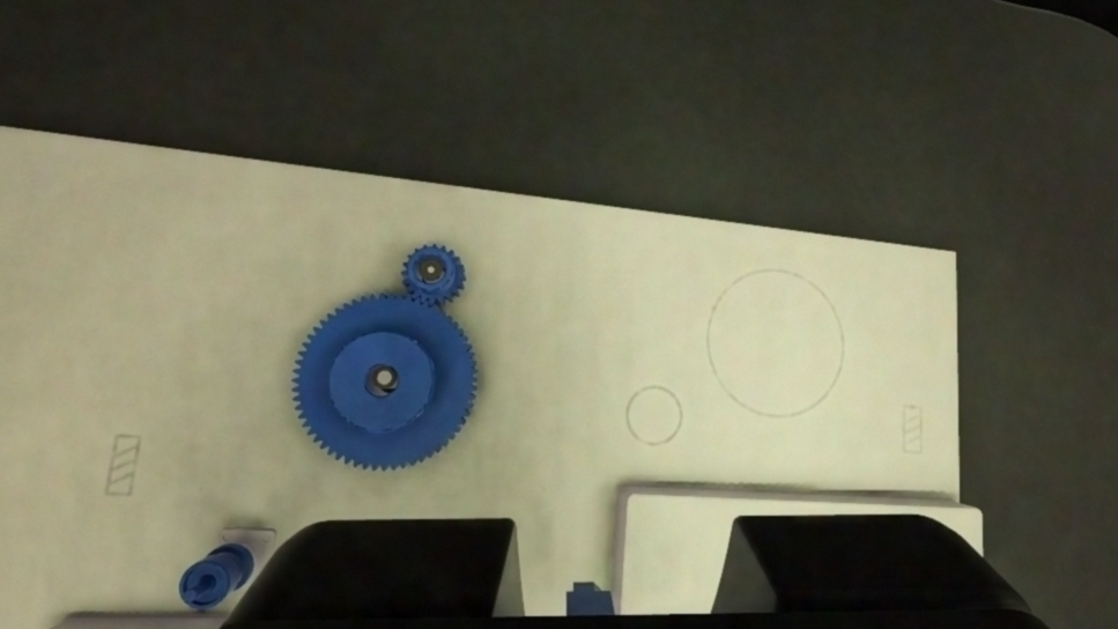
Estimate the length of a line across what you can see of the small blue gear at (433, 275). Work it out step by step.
Real size: about 2.2 cm
Endpoints: (401, 275), (464, 275)
Size in the image = 464 - 401 = 63 px
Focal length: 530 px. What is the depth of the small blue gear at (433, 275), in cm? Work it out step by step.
Distance = focal length * real size / size in the image = 530 * 2.2 / 63 = 18.5 cm
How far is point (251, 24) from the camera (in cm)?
20.9
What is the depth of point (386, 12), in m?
0.219
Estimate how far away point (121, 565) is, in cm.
17.5
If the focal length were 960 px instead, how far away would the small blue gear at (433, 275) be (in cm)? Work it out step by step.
Distance = focal length * real size / size in the image = 960 * 2.2 / 63 = 33.5 cm
